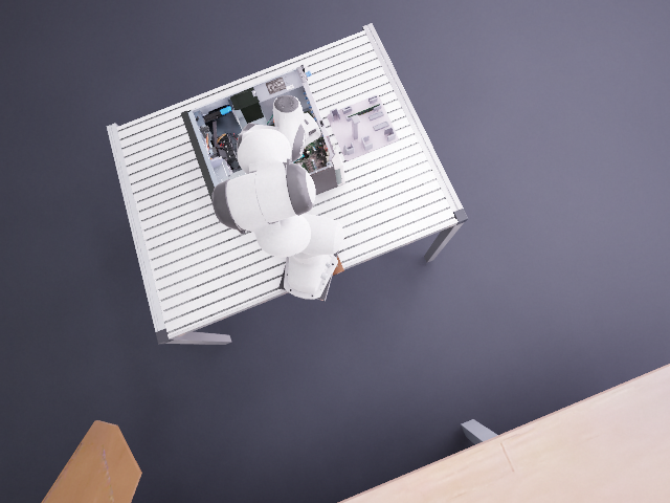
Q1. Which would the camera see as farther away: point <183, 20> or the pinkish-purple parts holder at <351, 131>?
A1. point <183, 20>

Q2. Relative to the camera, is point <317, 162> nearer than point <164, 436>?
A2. yes

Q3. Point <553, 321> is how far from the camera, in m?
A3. roughly 2.26 m

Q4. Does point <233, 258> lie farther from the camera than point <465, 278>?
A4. no

